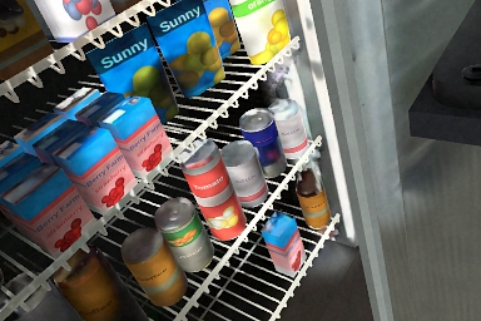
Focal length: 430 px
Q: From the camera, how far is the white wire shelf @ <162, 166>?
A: 447 millimetres
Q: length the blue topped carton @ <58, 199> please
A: 72 millimetres
